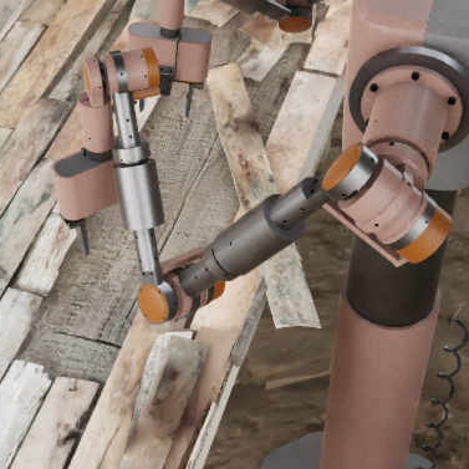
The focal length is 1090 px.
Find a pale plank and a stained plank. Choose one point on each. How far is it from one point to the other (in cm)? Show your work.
Pale plank: pixel (287, 128), depth ≈ 215.0 cm
Stained plank: pixel (240, 127), depth ≈ 213.5 cm
Offset in the image plane ≈ 9.4 cm
Depth offset = 215.0 − 213.5 = 1.5 cm
Distance = √(offset in the image plane² + depth offset²) = √(9.4² + 1.5²) = 9.5 cm
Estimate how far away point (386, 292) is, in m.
1.85
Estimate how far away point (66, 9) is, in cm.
247.5
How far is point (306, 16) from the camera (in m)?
2.01
